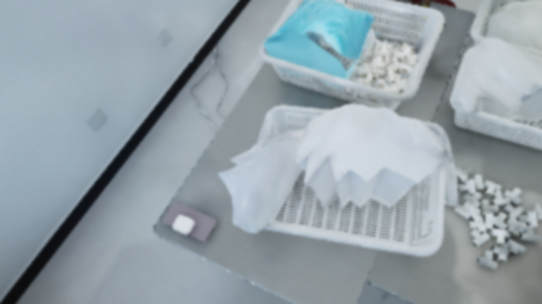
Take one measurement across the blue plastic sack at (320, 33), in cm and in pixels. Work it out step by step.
True span ≈ 24.5 cm
Opposite edges: (285, 21), (362, 49)
Span in pixels = √((362 − 285)² + (49 − 21)²) = 82 px
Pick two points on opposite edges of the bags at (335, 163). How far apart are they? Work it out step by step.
True span ≈ 57.8 cm
Opposite edges: (222, 179), (451, 148)
Span in pixels = √((451 − 222)² + (179 − 148)²) = 231 px
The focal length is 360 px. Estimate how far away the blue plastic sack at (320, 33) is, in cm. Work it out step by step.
Depth = focal length × true span / span in pixels = 360 × 24.5 / 82 = 107.6 cm
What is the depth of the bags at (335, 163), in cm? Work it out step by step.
Depth = focal length × true span / span in pixels = 360 × 57.8 / 231 = 90.1 cm
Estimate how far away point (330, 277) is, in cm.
93.6
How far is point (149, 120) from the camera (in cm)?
208.8
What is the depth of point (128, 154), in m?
2.037
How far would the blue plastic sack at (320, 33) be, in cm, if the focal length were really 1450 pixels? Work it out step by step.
Depth = focal length × true span / span in pixels = 1450 × 24.5 / 82 = 433.2 cm
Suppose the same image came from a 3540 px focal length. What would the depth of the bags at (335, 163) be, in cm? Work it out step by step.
Depth = focal length × true span / span in pixels = 3540 × 57.8 / 231 = 885.8 cm
